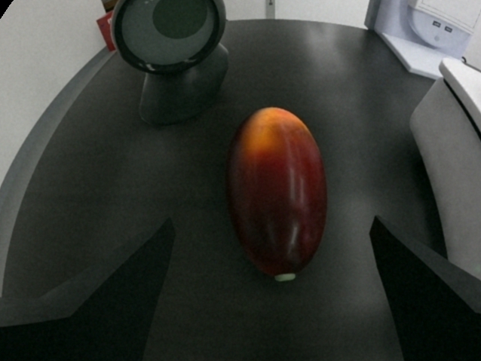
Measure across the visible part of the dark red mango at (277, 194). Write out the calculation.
Real size: about 5.9 cm
Edge pixels: (224, 194), (327, 194)
Apparent size = 327 - 224 = 103 px
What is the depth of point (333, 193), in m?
0.176
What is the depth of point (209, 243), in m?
0.158
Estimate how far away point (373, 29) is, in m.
0.358
